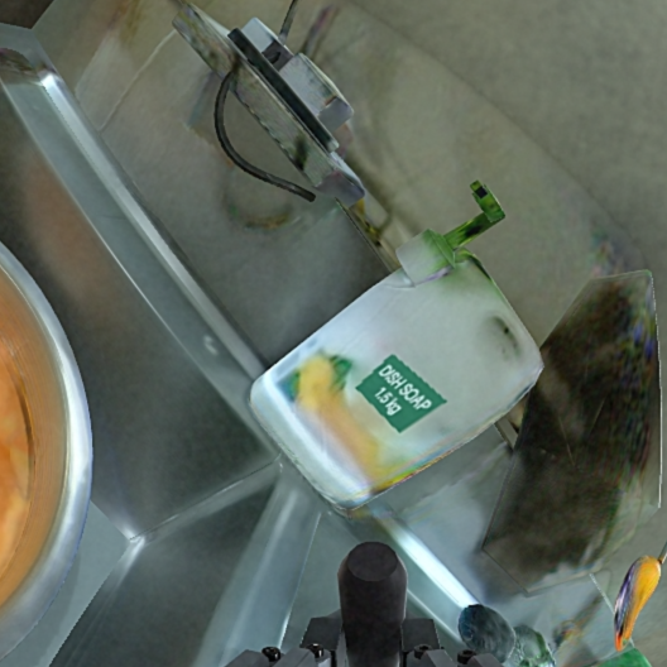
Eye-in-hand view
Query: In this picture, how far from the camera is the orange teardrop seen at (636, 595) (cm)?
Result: 30.3cm from the camera.
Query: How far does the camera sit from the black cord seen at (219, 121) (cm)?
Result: Its depth is about 34.1cm.
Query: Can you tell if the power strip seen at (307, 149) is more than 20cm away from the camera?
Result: Yep
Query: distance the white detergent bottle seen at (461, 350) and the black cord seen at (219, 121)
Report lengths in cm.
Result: About 26.4cm.
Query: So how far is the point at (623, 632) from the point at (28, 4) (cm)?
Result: Estimated: 98.1cm.
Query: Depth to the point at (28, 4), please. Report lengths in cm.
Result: 40.5cm or so.
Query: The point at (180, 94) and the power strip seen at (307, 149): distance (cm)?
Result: It comes to 15.8cm.
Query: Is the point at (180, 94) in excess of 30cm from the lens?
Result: Yep
